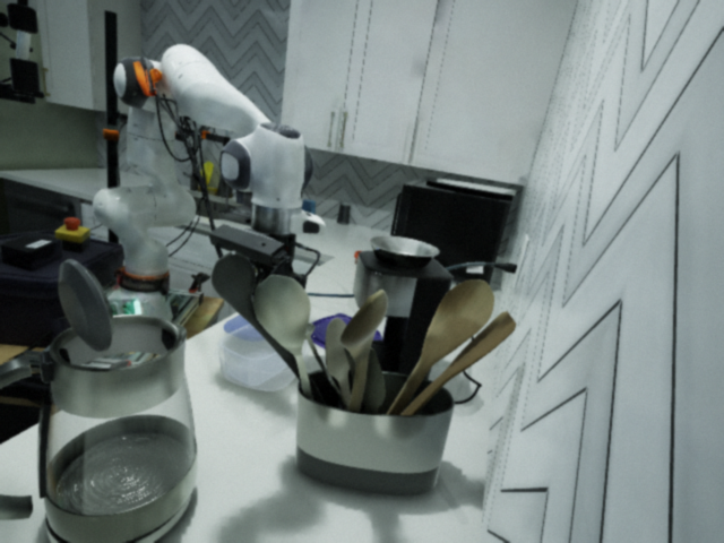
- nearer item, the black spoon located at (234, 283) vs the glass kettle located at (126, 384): glass kettle
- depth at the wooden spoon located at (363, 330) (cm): 42.3
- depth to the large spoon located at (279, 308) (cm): 47.6
